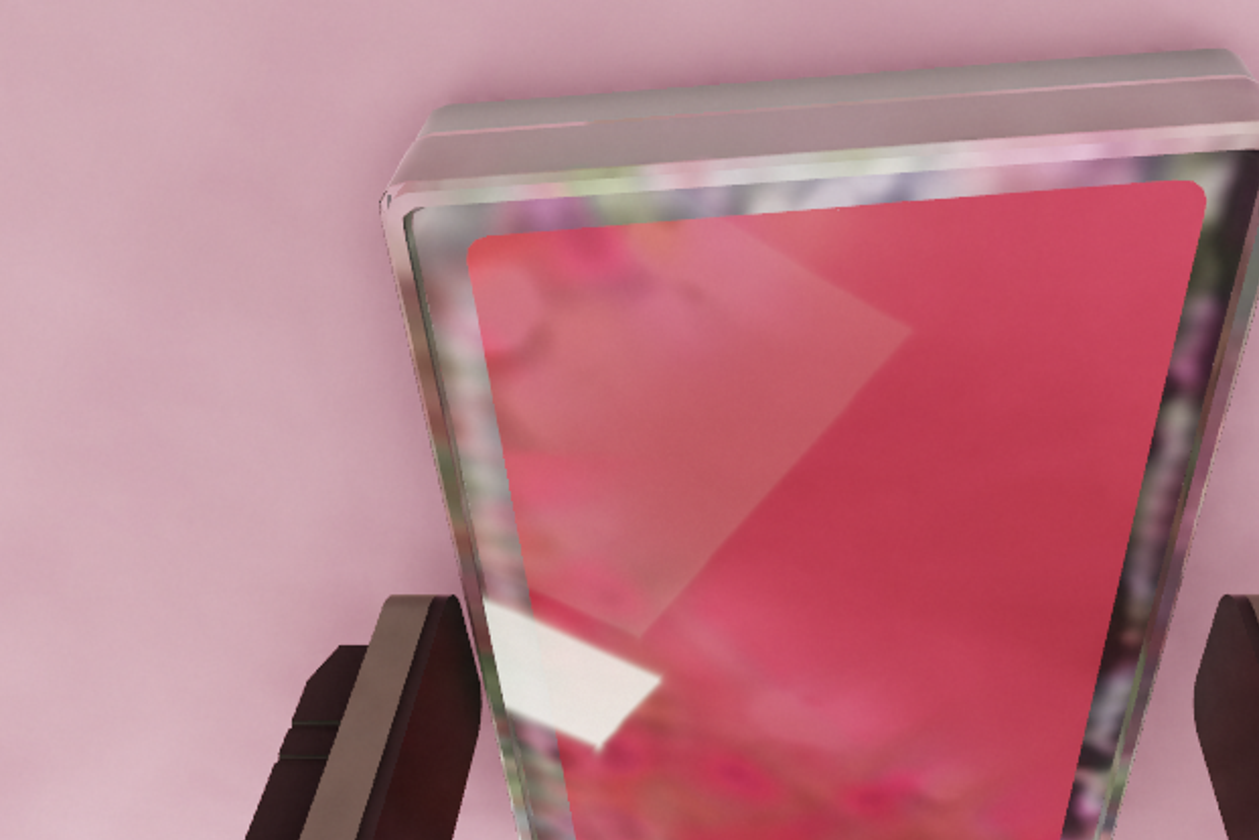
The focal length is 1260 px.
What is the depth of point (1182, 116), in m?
0.11
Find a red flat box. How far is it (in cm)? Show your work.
Pixel: (1026, 80)
Endpoints: (428, 119), (1244, 63)
Apparent span = sqrt((1244 - 428)**2 + (119 - 63)**2) = 818 px
True span ~ 7.5 cm
Distance from the camera = focal length * true span / apparent span = 1260 * 7.5 / 818 = 11.6 cm
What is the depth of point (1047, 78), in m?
0.11
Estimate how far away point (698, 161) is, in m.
0.11
